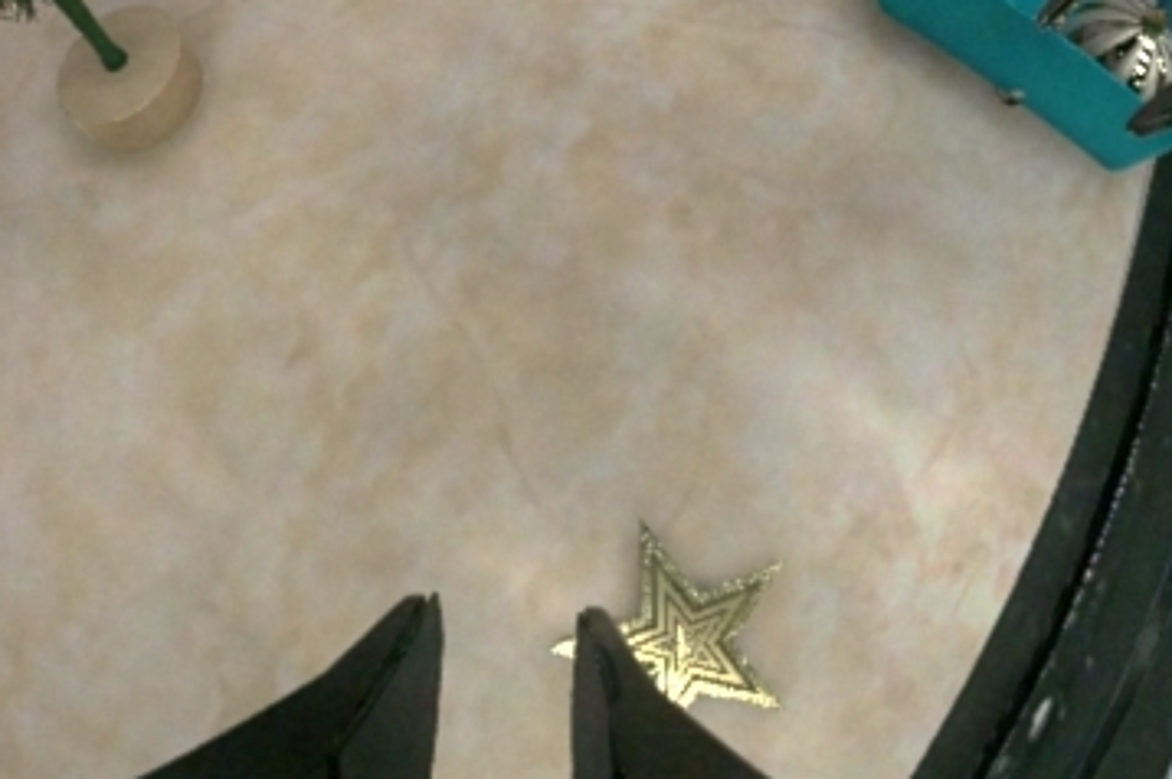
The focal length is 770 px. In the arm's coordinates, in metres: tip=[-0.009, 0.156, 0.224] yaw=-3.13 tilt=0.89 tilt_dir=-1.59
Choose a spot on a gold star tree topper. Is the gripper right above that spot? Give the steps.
Gold star tree topper: at (679, 639)
Where the gripper would land: (507, 547)
Offset right in the image ≈ 0.063 m
Offset up in the image ≈ -0.035 m
Image right, in the arm's axes = (cos(yaw), sin(yaw)) = (cos(-3.13), sin(-3.13)) = (-1.000, -0.012)
Image up, in the arm's axes = (-sin(yaw), cos(yaw)) = (0.012, -1.000)
Move = offset right × image right + offset up × image up = 0.063 × (-1.000, -0.012) + (-0.035) × (0.012, -1.000) = (-0.063, 0.034) m
New position = tip + move = (-0.009, 0.156) + (-0.063, 0.034) = (-0.072, 0.190) m
Length of the move = √((-0.063)² + 0.034²) = 0.072 m
Lined up (within 0.02 m)? 0.072 ≥ 0.02, so no
